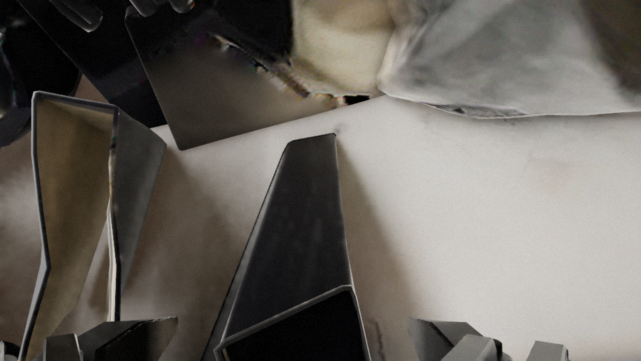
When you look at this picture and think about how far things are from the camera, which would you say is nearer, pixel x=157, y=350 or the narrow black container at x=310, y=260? Pixel x=157, y=350.
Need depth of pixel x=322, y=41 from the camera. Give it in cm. 37.7 cm.
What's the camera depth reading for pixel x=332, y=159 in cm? 32.5 cm.
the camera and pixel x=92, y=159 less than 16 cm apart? No.
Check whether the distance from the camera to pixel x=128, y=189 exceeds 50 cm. No.
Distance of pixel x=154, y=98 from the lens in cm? 44.0 cm.
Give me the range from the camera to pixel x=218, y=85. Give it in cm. 39.7 cm.
